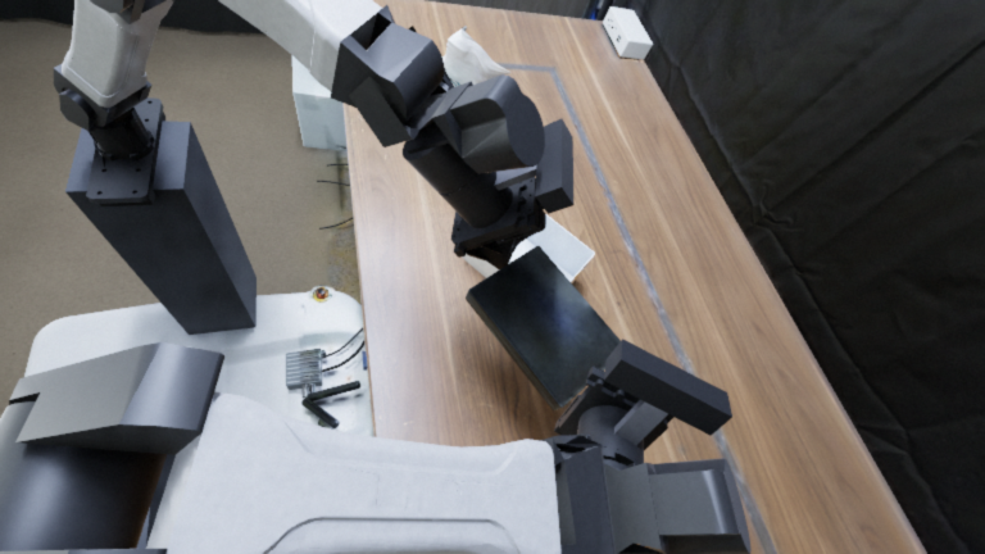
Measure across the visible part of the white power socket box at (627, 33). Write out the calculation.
Physical size ≈ 15.3 cm
Edges: (612, 6), (640, 58)
Apparent size = √((640 - 612)² + (58 - 6)²) = 59 px
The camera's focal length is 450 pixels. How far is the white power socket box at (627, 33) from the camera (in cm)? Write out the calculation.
Depth = focal length × physical size / apparent size = 450 × 15.3 / 59 = 116.7 cm
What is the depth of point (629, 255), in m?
0.794
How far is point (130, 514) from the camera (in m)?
0.188
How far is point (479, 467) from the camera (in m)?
0.228
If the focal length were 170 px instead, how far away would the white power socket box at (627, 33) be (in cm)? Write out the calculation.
Depth = focal length × physical size / apparent size = 170 × 15.3 / 59 = 44.1 cm
